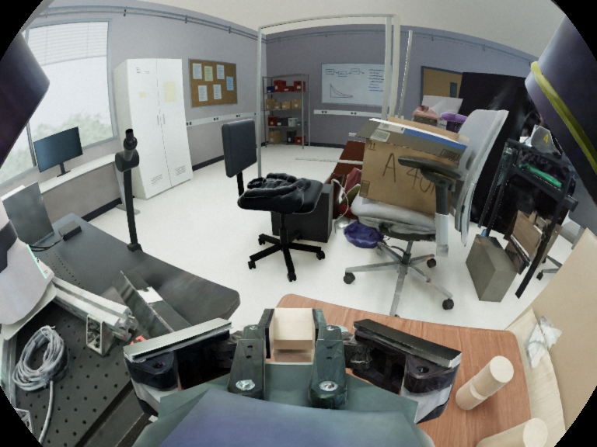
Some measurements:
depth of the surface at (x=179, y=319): 300mm
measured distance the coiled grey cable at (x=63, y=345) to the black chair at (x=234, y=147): 1199mm
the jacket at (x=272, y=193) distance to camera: 1184mm
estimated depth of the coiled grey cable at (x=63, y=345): 184mm
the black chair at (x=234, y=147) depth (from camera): 1221mm
